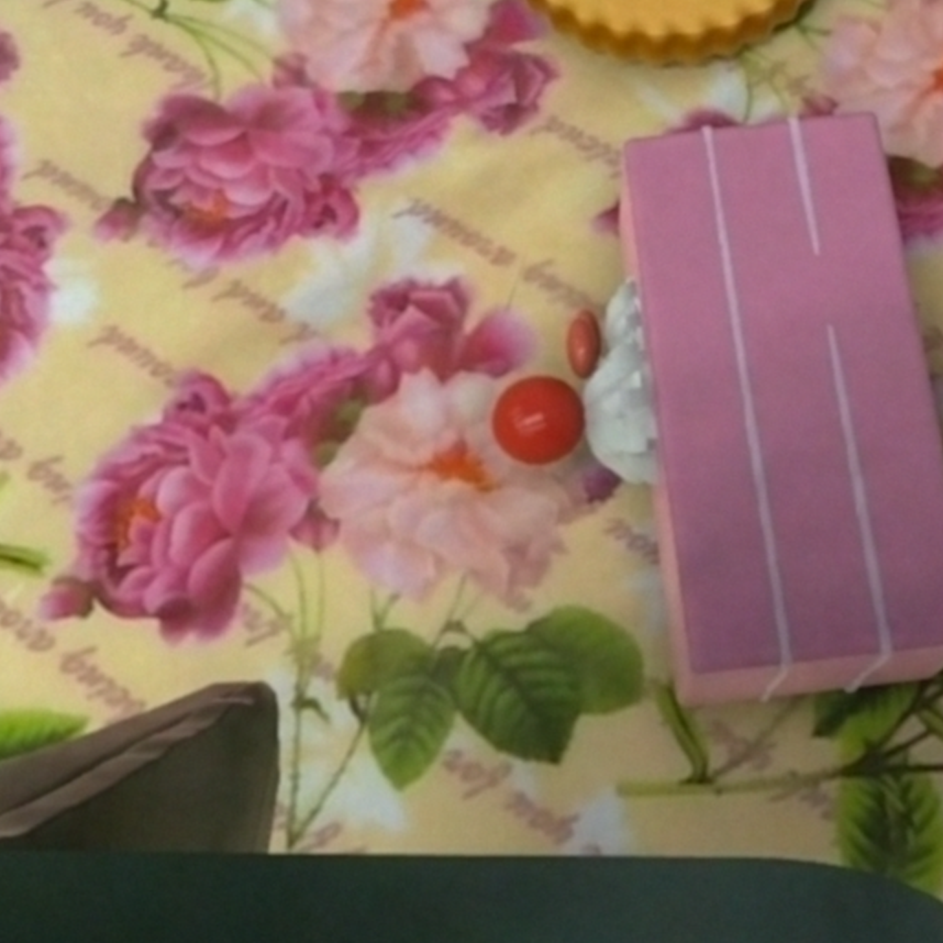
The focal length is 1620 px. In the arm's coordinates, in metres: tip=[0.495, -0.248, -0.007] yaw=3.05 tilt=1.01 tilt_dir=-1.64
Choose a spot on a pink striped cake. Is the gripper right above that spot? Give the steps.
Pink striped cake: pixel (720, 378)
Going straight down, the gripper lands at: (661, 755)
Gap right in the picture ≈ 0.007 m
Gap up in the picture ≈ 0.039 m
Picture right, in the arm's axes = (cos(yaw), sin(yaw)) = (cos(3.05), sin(3.05)) = (-0.996, 0.091)
Picture up, in the arm's axes = (-sin(yaw), cos(yaw)) = (-0.091, -0.996)
Move = gap right * picture right + gap up * picture up = 0.007 * (-0.996, 0.091) + 0.039 * (-0.091, -0.996) = (-0.011, -0.038) m
Goal = tip + move = (0.495, -0.248) + (-0.011, -0.038) = (0.484, -0.286) m
Length of the move = sqrt((-0.011)^2 + (-0.038)^2) = 0.040 m
Lined up (within 0.02 m)? 0.040 >= 0.02, so no
